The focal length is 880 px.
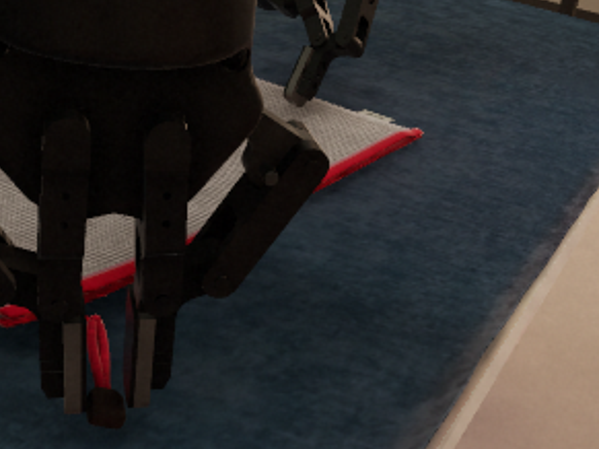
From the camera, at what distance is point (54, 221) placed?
0.26m

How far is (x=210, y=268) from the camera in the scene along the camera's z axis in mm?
284

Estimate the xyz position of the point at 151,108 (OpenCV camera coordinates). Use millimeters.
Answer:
(-41, -33, 255)

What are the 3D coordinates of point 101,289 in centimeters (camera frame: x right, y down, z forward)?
(-7.9, 2.6, 37.0)

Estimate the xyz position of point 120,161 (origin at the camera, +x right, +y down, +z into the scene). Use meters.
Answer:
(-0.051, -0.018, 0.260)

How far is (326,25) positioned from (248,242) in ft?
1.19

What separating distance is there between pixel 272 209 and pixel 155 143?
0.149ft

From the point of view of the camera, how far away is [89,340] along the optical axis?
33.8cm

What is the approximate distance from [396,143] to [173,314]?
306mm

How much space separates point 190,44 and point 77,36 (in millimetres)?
27

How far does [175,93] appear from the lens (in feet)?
0.84

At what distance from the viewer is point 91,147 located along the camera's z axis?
0.841ft

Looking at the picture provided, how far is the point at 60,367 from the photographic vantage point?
293mm

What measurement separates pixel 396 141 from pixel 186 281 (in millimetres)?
306

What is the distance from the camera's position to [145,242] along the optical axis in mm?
268

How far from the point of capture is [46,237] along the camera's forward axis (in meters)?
0.26

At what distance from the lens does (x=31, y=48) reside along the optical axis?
0.22 metres
